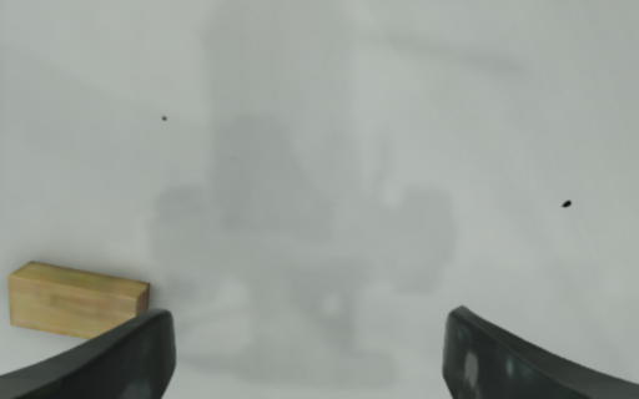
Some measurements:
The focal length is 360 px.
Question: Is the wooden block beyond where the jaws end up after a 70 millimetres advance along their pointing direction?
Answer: nope

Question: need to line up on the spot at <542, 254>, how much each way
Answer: right: 114 millimetres, up: 6 millimetres

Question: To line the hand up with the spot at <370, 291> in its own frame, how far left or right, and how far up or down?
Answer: right: 29 millimetres, down: 15 millimetres

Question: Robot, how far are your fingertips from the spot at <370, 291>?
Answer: 77 millimetres

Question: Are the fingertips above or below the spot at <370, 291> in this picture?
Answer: below

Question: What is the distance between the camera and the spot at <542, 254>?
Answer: 182 millimetres

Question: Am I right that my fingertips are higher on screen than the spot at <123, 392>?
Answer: yep

